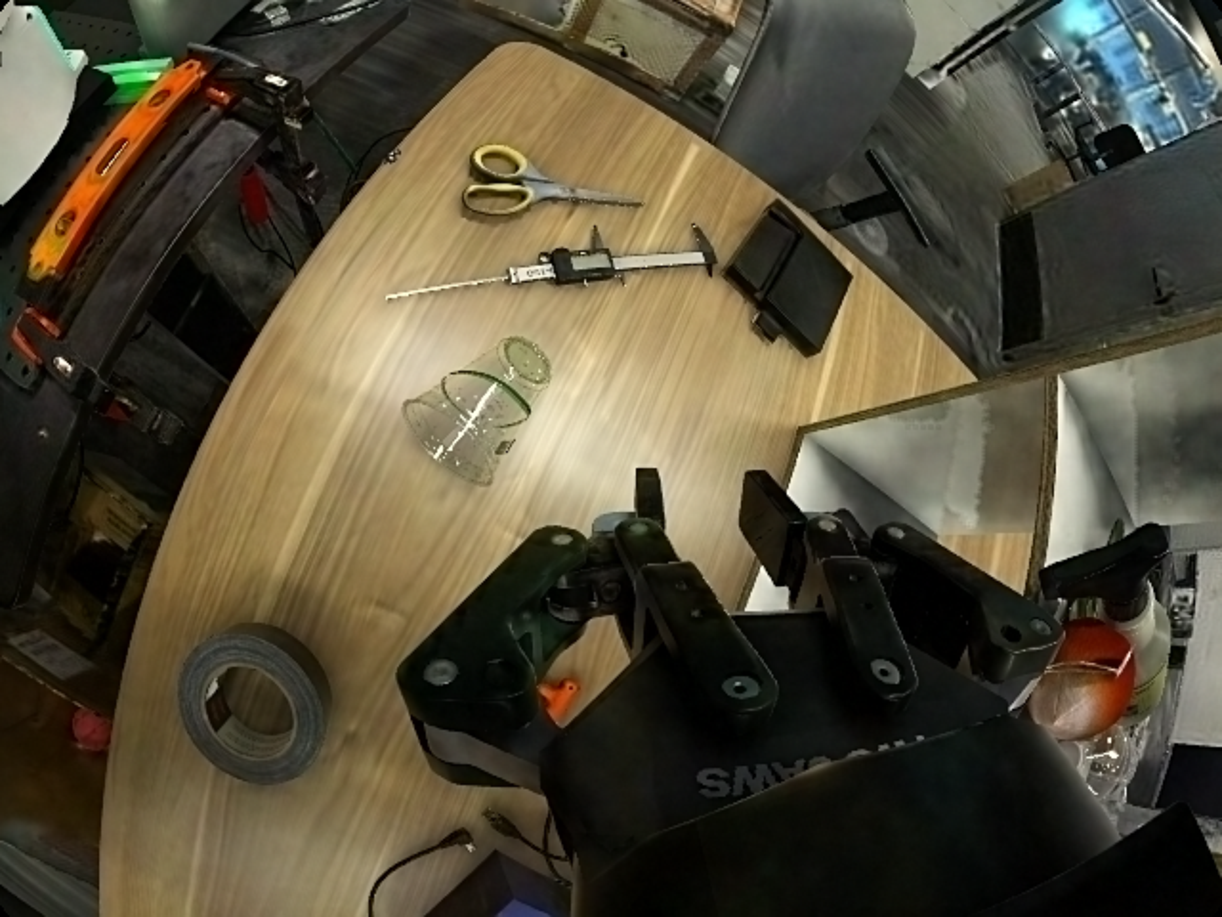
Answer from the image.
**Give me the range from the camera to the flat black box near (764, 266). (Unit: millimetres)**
549 mm

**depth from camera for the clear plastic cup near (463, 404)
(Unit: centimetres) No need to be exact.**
36 cm

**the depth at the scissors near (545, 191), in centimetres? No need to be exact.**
48 cm

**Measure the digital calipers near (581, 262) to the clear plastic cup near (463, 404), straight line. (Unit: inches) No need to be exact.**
8 in

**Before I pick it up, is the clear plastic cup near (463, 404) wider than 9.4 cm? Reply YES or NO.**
NO

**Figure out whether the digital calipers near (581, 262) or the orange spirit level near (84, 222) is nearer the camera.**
the orange spirit level

